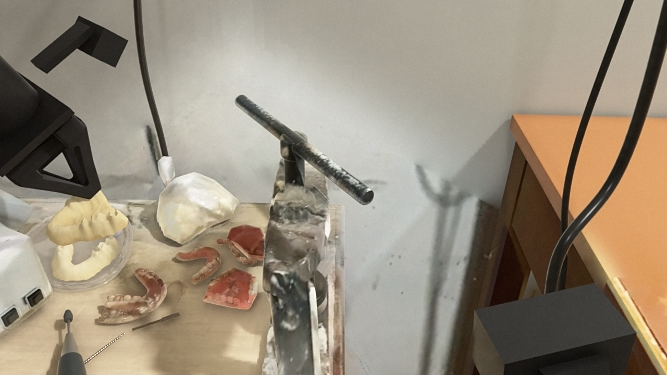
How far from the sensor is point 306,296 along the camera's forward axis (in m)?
0.426

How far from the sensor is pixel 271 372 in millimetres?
474

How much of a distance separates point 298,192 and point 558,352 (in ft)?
1.015

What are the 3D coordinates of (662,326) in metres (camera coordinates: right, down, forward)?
(0.228, 0.096, 0.380)

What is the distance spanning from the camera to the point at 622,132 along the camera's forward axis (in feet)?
2.061

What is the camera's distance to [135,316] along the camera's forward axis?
53.0cm

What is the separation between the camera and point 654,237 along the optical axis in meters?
0.464

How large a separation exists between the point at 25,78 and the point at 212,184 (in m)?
0.250

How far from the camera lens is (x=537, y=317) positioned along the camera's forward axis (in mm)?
173

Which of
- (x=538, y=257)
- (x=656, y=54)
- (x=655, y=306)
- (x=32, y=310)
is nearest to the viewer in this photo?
(x=656, y=54)

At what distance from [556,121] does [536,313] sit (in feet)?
1.730

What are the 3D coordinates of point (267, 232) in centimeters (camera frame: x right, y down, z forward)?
(-5.3, 3.6, 44.2)

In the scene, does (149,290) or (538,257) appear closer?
(149,290)

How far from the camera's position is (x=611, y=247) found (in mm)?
451

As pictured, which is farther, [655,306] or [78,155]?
[78,155]

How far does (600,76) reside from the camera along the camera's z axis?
38.1 centimetres

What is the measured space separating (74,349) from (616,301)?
1.463 feet
